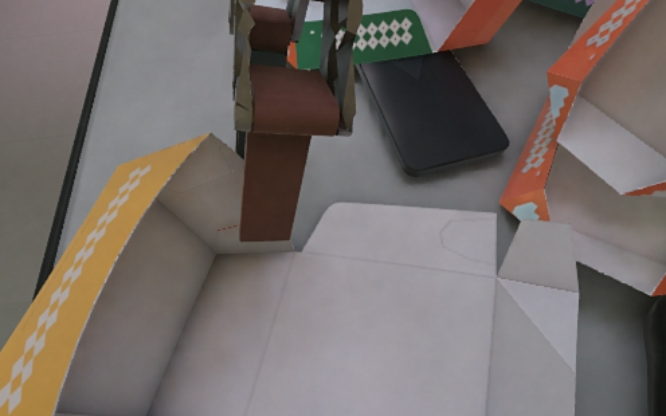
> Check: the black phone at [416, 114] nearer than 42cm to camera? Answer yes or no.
yes
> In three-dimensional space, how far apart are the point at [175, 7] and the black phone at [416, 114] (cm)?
25cm
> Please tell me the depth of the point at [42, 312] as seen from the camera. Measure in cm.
11cm
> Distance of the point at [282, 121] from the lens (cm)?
9cm
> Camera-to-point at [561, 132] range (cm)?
21cm
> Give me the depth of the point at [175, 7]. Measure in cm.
32cm
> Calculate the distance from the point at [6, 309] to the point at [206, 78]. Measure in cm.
118cm
